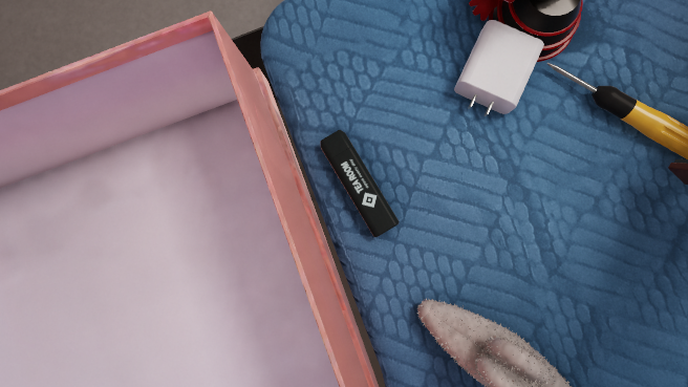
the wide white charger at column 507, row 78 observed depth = 30.0 cm
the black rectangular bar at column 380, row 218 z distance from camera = 30.8 cm
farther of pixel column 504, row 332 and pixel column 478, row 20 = pixel column 478, row 20
